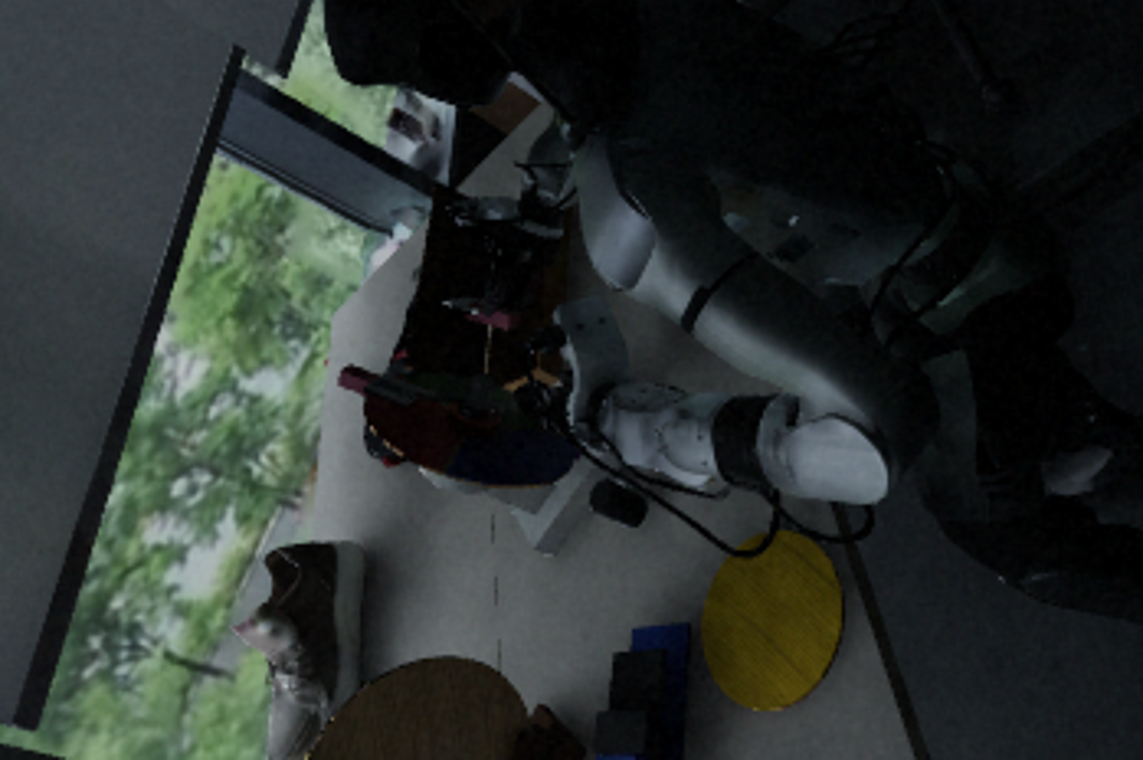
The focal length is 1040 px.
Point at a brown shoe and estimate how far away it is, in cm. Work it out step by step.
Pixel: (332, 666)
Edges: (252, 648), (362, 651)
Apparent span = √((362 - 252)² + (651 - 648)²) = 110 px
Physical span ≈ 12.7 cm
Depth = focal length · physical span / apparent span = 1040 · 12.7 / 110 = 120.1 cm
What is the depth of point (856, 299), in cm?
175.1
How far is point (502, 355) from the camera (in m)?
1.254
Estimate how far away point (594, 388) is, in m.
0.826
